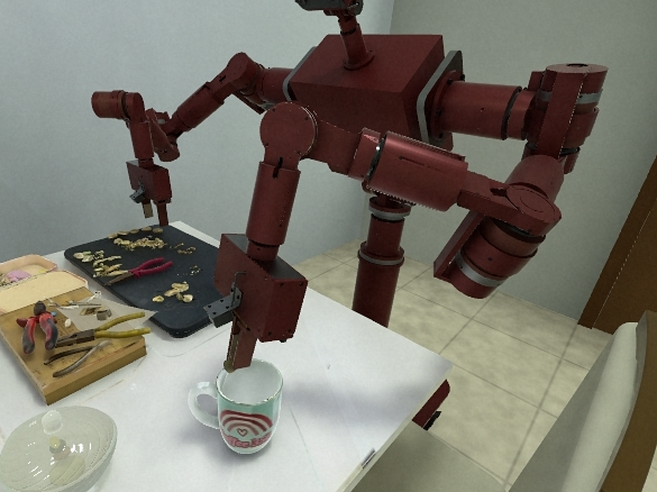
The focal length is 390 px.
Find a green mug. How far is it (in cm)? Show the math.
Position in the image: (259, 395)
Endpoints: (217, 428), (272, 365)
Size in the image = sqrt((272 - 217)^2 + (428 - 365)^2) = 84 px
True size: about 11.2 cm
Distance from the camera = focal length * true size / size in the image = 390 * 11.2 / 84 = 52.0 cm
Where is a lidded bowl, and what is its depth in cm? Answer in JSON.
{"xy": [63, 445], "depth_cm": 42.2}
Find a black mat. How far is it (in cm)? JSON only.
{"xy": [178, 319], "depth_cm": 72.6}
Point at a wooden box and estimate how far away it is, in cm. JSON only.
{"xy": [85, 372], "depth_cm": 59.7}
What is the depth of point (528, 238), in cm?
43.4
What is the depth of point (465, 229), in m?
0.46
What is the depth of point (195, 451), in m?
0.52
